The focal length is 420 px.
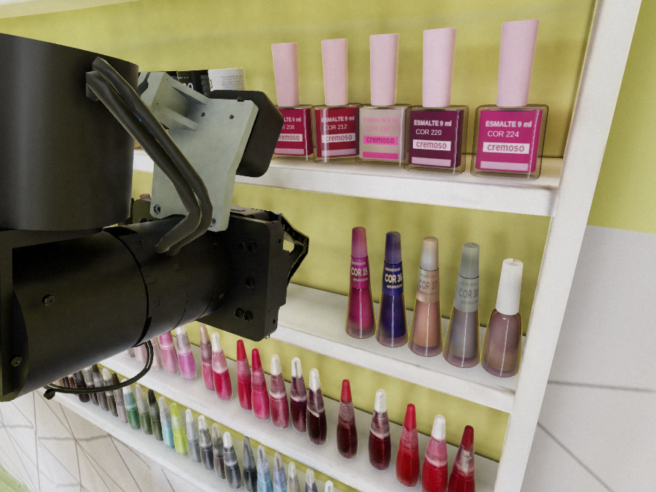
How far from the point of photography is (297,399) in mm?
419

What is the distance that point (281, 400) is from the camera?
426mm

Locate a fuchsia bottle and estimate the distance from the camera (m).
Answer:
[515, 120], 0.230 m

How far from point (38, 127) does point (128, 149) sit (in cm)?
3.1

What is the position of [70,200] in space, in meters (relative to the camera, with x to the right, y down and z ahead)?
(-0.085, -0.015, 0.136)

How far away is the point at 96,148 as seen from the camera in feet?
0.451

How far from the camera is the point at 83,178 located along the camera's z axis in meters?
0.137

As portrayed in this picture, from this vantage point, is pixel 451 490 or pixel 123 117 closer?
pixel 123 117

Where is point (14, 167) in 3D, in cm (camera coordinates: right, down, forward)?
(-9.7, -2.4, 12.6)

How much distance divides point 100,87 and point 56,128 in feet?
0.067

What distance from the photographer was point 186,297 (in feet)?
0.650

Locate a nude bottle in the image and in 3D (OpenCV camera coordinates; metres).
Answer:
(373, 118), at (0.029, -0.084, 0.276)

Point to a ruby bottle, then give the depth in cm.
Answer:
[338, 133], 29.6 cm

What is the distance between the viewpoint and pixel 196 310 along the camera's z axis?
0.688ft

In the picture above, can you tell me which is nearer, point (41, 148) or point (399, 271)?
point (41, 148)

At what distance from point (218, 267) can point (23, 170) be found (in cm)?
10.3

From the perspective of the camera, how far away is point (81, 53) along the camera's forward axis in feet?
0.412

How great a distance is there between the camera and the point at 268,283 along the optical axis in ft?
0.714

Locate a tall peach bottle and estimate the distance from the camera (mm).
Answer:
[429, 286], 306 mm

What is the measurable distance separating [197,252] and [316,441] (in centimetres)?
29.1

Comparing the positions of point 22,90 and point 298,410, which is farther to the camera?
point 298,410

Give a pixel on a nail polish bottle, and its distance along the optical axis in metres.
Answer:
(438, 135), 0.252 metres
